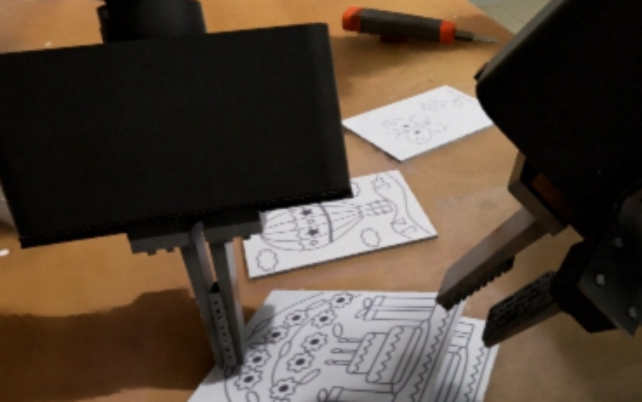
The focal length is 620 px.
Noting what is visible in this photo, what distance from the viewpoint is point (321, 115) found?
11.39 inches

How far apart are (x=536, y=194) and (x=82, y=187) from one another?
7.50 inches

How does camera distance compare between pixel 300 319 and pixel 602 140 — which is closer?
pixel 602 140

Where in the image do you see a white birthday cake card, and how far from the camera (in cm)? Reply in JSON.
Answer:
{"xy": [348, 340], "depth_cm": 31.4}

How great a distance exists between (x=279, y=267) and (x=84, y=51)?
164mm

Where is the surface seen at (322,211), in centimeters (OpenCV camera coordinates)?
(0.3, 0.8, 44.2)

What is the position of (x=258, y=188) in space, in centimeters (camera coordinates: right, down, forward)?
(-2.6, -0.5, 29.4)

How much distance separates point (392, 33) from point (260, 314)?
450mm

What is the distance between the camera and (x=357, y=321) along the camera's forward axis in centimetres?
32.5

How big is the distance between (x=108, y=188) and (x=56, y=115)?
3.4 cm

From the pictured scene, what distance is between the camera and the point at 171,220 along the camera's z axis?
29.8 cm

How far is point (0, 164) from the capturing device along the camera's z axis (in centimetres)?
29.1

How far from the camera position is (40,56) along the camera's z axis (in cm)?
28.3

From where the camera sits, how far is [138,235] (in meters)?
0.30

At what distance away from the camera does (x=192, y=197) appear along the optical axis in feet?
0.96

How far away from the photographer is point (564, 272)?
19.1 centimetres

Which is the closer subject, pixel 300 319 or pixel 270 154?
pixel 270 154

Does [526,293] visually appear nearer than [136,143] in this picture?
Yes
